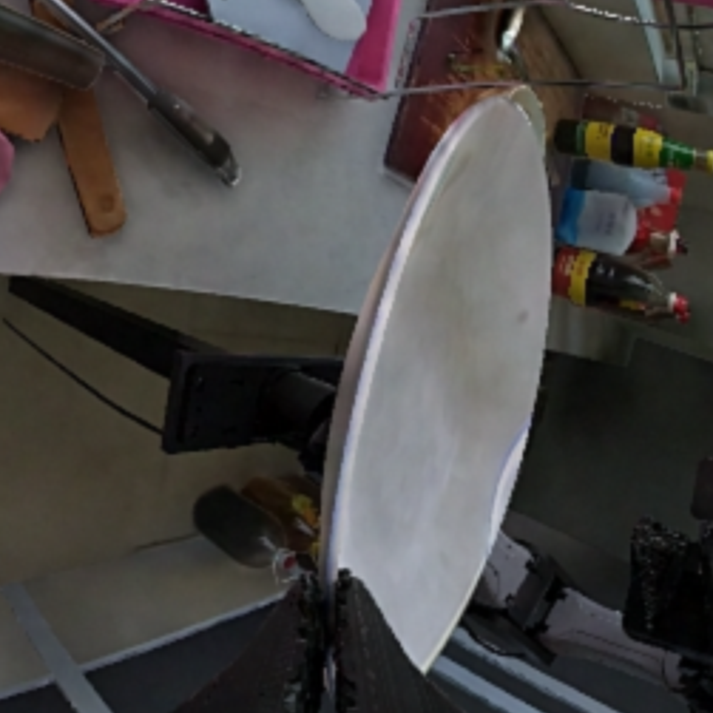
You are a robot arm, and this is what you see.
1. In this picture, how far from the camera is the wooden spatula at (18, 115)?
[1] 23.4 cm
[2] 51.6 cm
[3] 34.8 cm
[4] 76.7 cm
1
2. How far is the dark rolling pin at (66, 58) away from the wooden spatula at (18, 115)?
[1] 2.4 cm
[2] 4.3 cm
2
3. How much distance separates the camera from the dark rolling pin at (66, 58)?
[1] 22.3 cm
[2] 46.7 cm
1
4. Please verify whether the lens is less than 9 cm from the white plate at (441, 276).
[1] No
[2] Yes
1
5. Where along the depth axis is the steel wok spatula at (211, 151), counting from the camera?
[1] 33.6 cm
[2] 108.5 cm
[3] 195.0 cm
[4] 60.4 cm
1
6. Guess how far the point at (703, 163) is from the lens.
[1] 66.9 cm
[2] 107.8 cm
1
